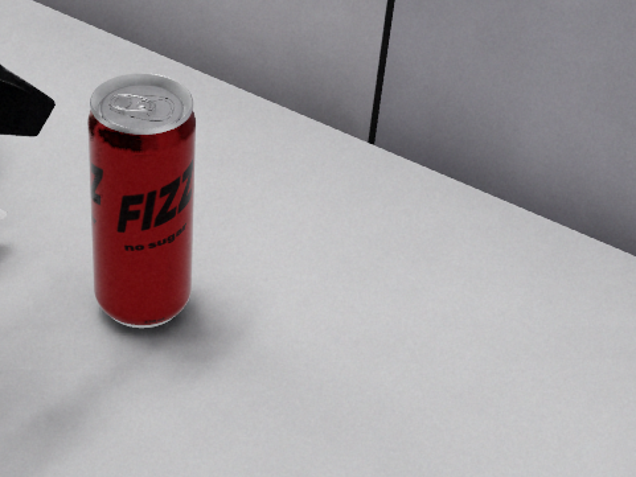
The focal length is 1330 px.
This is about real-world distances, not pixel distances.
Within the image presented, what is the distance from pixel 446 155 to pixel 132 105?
0.305 meters

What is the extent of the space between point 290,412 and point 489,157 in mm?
275

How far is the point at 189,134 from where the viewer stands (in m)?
0.708

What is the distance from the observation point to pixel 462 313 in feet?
2.677

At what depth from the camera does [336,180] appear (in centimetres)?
90.9

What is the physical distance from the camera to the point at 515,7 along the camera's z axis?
853 mm

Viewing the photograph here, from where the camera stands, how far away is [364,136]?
38.66 inches

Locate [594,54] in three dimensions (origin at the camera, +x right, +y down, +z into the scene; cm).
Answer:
(17.4, -11.6, 83.8)

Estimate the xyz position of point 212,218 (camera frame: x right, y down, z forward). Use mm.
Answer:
(-69, -13, 867)

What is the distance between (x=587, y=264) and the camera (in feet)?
2.825

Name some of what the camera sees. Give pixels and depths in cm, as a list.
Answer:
- red drink can (161, 168): 70.5 cm

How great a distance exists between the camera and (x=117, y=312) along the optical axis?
2.529 ft

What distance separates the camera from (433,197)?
2.963ft
